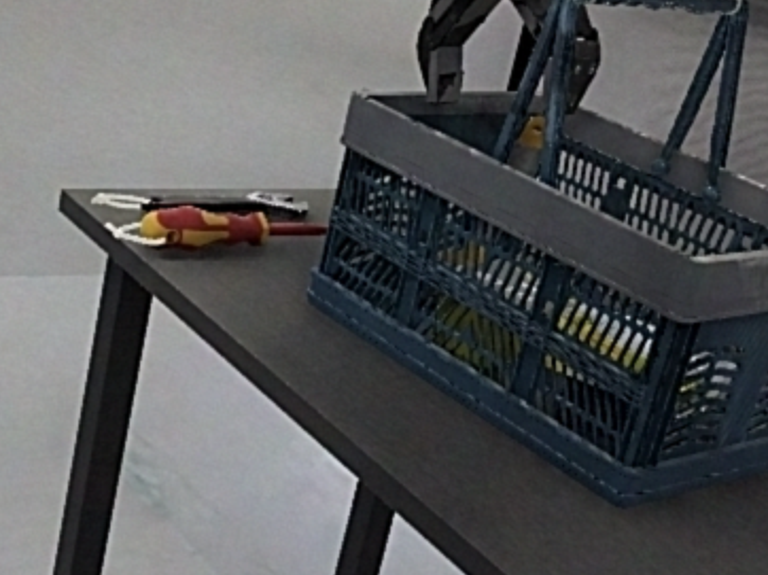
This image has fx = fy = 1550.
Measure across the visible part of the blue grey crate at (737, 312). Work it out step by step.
Actual size ≈ 31.4 cm
Edge pixels: (485, 420), (746, 27)
Size in pixels = sqrt((746 - 485)^2 + (420 - 27)^2) = 472 px
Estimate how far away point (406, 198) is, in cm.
100.1
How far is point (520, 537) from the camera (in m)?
0.82
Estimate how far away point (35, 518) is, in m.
2.38
